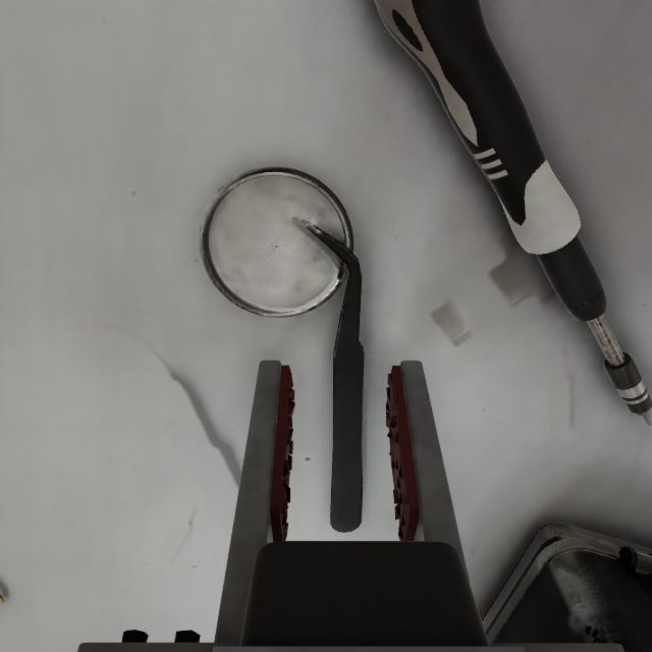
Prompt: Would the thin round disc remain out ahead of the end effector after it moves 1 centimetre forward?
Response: yes

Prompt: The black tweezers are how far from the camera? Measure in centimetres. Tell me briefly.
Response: 16.3 centimetres, roughly.

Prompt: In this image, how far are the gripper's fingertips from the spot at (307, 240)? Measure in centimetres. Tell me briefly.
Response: About 3.9 centimetres from the spot at (307, 240).

